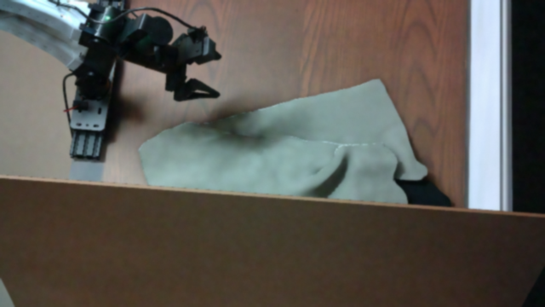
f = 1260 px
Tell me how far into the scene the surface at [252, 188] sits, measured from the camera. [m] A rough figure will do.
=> 2.5 m
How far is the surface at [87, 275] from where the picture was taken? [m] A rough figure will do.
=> 2.0 m
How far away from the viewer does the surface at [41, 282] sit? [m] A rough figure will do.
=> 2.0 m
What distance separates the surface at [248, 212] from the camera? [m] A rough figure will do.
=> 1.7 m
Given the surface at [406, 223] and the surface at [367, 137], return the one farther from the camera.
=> the surface at [367, 137]
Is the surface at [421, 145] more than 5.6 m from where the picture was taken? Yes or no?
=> no
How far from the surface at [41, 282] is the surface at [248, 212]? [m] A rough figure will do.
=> 0.5 m
